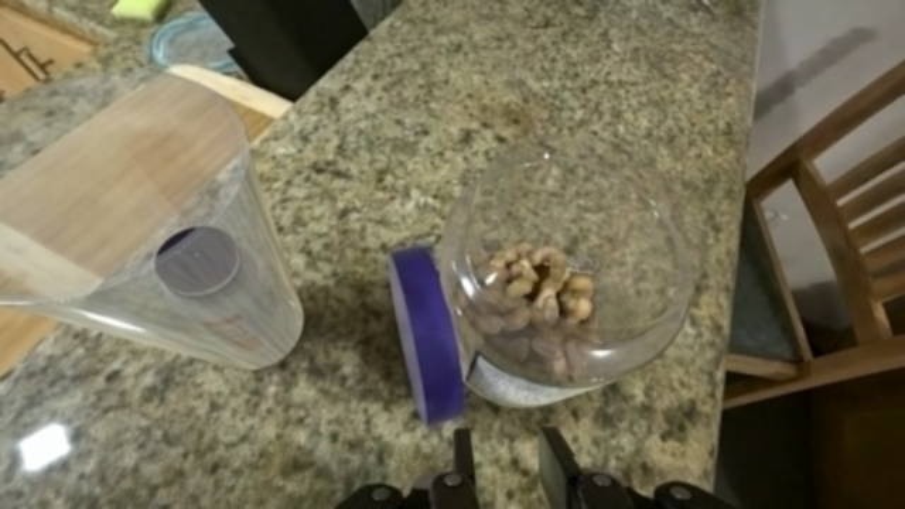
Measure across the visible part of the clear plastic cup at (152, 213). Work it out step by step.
True span ~ 12.4 cm
Edge pixels: (152, 72), (152, 346)
Apparent span = 346 - 72 = 274 px
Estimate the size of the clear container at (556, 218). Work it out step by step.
True span ~ 12.4 cm
Edge pixels: (442, 293), (701, 234)
Apparent span = sqrt((701 - 442)**2 + (293 - 234)**2) = 266 px
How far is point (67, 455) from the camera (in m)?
0.26
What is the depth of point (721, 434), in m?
1.21
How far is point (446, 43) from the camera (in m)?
0.51
